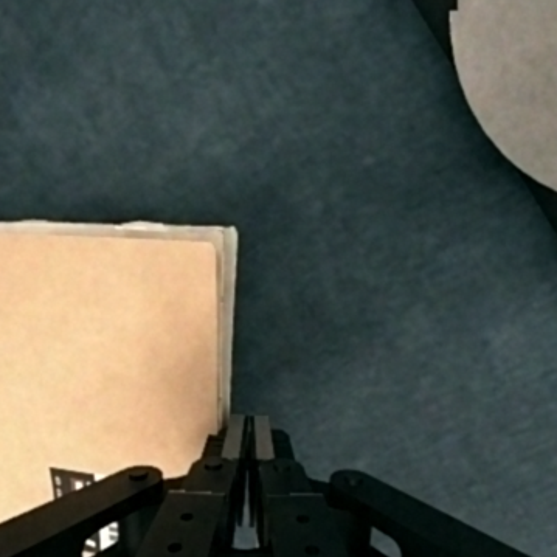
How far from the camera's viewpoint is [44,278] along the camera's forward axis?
0.484 ft

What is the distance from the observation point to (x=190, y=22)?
0.673 feet

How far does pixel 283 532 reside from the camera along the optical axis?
7.0 cm

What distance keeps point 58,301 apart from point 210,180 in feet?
0.293

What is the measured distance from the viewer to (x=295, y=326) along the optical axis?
199 mm

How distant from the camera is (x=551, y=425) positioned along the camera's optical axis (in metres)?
0.183

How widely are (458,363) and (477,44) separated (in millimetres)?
119

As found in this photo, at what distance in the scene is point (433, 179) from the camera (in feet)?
0.625

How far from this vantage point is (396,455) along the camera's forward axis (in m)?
0.192

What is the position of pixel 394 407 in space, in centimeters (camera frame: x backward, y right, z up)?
(-19.2, 5.5, -6.4)

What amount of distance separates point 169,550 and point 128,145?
18.6 cm

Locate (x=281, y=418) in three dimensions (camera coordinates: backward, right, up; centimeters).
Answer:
(-20.0, 0.2, -7.2)

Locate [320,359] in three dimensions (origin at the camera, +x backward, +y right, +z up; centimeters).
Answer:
(-19.7, 2.0, -4.2)

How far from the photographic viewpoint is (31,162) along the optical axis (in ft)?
0.711

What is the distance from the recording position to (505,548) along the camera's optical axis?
7.6 cm
